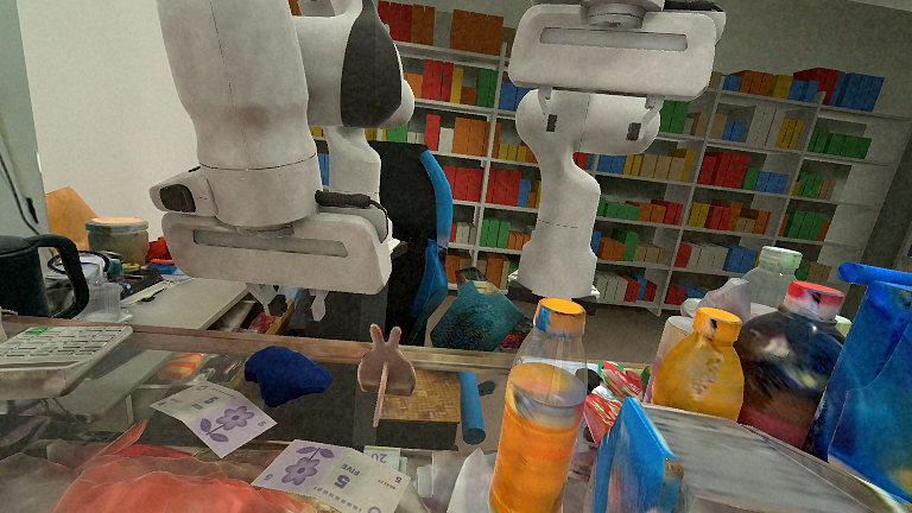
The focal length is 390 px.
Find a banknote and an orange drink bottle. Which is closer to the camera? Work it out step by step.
Banknote: at (331, 486), depth: about 34.8 cm
Orange drink bottle: at (543, 454), depth: about 29.7 cm
Depths: 29.7 < 34.8
Closer to the camera: orange drink bottle
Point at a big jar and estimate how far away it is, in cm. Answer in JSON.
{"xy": [127, 235], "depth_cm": 115.6}
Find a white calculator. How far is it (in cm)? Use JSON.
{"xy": [49, 362], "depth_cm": 45.0}
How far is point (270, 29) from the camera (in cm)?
25.3
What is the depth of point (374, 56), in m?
0.34
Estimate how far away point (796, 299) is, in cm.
32.4
